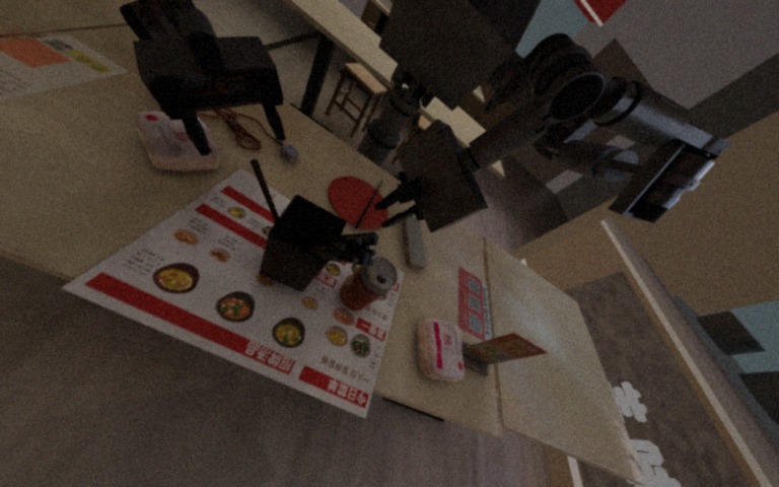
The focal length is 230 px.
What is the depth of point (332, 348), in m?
0.393
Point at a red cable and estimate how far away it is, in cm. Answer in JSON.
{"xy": [289, 154], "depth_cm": 53.7}
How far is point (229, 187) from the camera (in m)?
0.439
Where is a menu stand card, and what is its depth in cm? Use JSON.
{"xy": [482, 351], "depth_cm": 50.9}
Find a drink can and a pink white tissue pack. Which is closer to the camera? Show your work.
Drink can: pixel (359, 290), depth ≈ 38.3 cm
Pink white tissue pack: pixel (443, 338), depth ≈ 46.9 cm
Depths: 38.3 < 46.9
Closer to the camera: drink can
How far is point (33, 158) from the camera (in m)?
0.313
